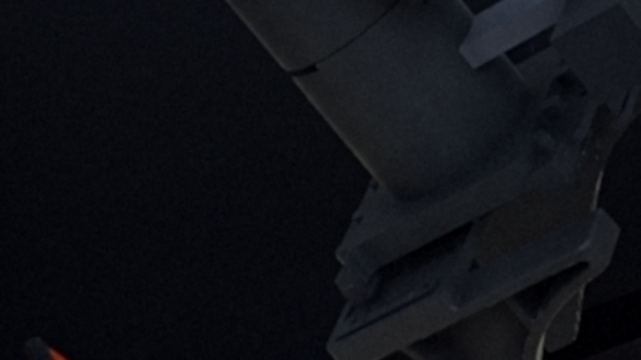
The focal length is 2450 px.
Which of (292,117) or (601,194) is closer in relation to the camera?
(601,194)

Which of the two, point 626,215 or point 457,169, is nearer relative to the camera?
point 457,169

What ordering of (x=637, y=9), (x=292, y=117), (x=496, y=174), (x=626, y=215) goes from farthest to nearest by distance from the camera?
(x=292, y=117), (x=626, y=215), (x=496, y=174), (x=637, y=9)

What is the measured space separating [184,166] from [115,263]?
0.315 feet

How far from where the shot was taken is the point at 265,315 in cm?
123.7

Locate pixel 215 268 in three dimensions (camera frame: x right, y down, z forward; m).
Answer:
(-0.055, 0.046, 1.277)

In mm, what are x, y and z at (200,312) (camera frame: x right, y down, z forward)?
(-61, 68, 1244)

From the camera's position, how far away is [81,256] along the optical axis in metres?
1.298

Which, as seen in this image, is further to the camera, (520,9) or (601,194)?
(601,194)

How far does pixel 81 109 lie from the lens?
1.425m

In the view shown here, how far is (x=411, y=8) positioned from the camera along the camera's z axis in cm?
74.8

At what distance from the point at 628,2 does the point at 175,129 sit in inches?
28.53

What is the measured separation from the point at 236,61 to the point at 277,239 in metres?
0.193

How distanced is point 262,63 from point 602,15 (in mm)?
768

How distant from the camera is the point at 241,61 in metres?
1.455

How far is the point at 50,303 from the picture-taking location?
1.263m

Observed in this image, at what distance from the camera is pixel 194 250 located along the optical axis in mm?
1292

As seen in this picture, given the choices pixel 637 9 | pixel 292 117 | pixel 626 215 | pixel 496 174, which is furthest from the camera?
pixel 292 117

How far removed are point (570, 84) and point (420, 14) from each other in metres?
0.058

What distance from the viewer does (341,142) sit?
4.491 ft

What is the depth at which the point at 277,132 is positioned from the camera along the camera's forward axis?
138.5cm

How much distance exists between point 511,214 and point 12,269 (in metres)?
0.503

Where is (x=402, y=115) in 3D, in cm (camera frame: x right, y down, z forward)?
(2.5, -2.0, 75.3)
